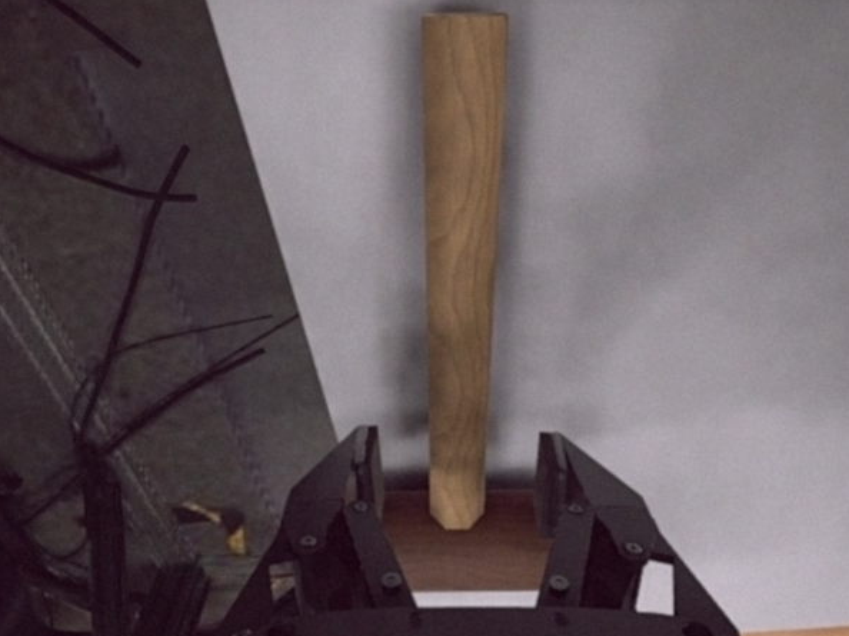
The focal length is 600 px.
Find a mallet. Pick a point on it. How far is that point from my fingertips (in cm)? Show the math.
Where the fingertips would meet: at (457, 460), depth: about 19.0 cm
Mallet: at (502, 532), depth: about 20.0 cm
Ahead = object depth - fingertip depth = 20.0 - 19.0 = 1.0 cm
Right of the fingertips: about 1.5 cm
Down from the fingertips: about 2.5 cm
Distance = sqrt(ahead^2 + right^2 + down^2) = sqrt(1.0^2 + 1.5^2 + 2.5^2) = 3.1 cm
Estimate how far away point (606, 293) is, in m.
0.176
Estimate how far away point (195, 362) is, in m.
0.911
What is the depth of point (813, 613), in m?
0.279
